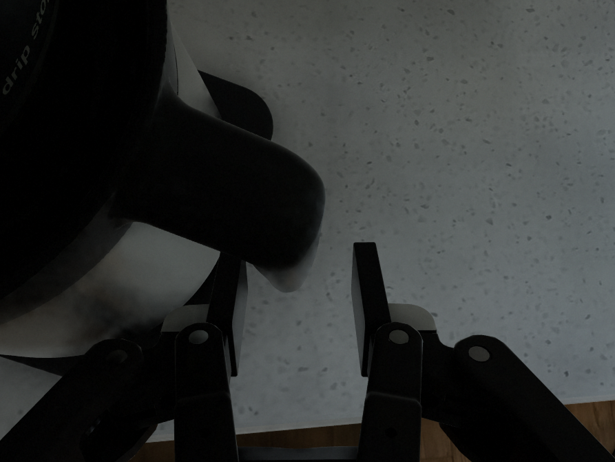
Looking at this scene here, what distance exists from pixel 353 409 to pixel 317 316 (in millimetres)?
58

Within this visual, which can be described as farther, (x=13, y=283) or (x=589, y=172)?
(x=589, y=172)

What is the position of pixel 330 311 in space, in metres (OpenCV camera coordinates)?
(0.014, 0.048, 0.321)

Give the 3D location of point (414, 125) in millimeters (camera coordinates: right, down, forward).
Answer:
(70, -68, 344)

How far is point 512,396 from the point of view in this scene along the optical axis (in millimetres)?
115

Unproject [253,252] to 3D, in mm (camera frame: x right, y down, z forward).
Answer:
(-12, 5, 117)

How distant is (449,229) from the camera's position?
33.8 cm

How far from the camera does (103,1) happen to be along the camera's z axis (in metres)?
0.132

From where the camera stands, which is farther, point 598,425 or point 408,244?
point 598,425

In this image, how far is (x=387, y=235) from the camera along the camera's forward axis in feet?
1.089

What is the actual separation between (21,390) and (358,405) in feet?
0.624

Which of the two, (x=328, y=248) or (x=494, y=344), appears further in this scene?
(x=328, y=248)

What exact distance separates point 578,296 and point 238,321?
271 mm

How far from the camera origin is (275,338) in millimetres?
315

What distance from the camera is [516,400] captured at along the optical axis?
4.50 inches

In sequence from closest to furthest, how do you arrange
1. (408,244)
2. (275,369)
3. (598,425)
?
(275,369) → (408,244) → (598,425)

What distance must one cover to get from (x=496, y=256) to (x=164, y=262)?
0.234 m

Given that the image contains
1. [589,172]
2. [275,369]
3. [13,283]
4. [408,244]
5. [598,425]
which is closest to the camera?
[13,283]

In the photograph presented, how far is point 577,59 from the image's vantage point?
366 mm

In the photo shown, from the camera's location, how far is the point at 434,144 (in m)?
0.344

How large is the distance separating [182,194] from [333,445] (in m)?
1.192

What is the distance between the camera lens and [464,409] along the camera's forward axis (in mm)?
129

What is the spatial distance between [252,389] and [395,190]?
0.489 ft
